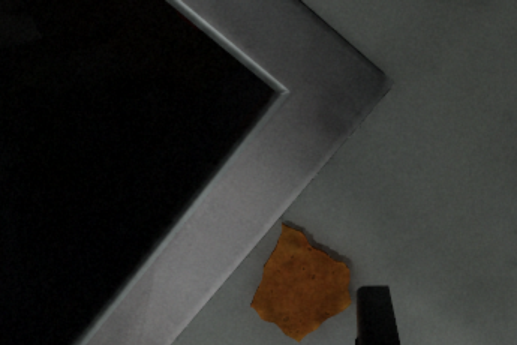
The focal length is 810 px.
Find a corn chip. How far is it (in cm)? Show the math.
Pixel: (294, 270)
Opposite edges: (264, 264), (340, 313)
Apparent span = √((340 − 264)² + (313 − 264)²) = 90 px
True span ≈ 2.2 cm
Depth = focal length × true span / apparent span = 810 × 2.2 / 90 = 19.8 cm
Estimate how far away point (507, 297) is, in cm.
19.9
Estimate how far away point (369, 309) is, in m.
0.154
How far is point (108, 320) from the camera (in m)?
0.197
